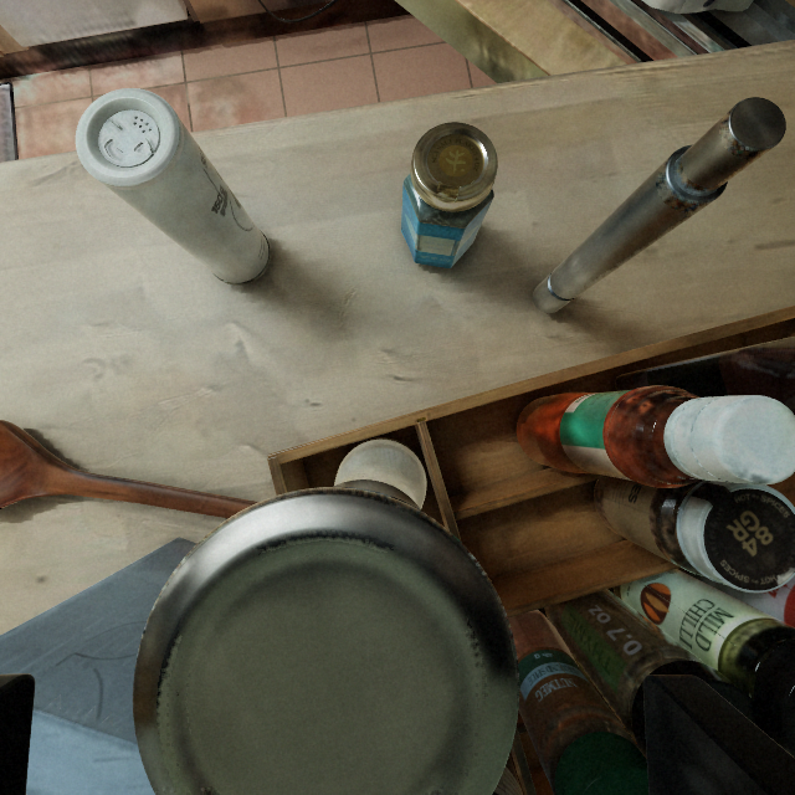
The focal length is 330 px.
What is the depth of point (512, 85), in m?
0.276
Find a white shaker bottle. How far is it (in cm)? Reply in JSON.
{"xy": [128, 121], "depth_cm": 15.7}
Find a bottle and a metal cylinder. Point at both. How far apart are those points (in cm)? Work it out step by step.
Bottle: at (591, 436), depth: about 15.3 cm
Metal cylinder: at (672, 191), depth: about 13.1 cm
Difference across the image: about 10.2 cm
Depth difference = 15.3 - 13.1 = 2.2 cm
Straight-line distance = sqrt(difference across the image^2 + depth difference^2) = sqrt(10.2^2 + 2.2^2) = 10.4 cm
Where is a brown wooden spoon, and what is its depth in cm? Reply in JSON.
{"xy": [40, 480], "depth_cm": 24.0}
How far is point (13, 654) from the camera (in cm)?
13.0
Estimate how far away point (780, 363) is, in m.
0.145
